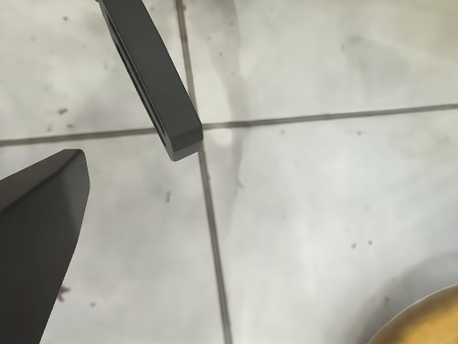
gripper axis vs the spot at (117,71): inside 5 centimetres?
no
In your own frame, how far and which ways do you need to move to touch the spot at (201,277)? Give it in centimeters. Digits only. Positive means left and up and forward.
[3.0, -16.5, 14.4]
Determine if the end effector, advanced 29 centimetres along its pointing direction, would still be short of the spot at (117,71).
no
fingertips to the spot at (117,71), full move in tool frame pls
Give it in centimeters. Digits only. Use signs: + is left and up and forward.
[8.8, -5.3, 22.6]
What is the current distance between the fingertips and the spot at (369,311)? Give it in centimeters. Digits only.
26.2
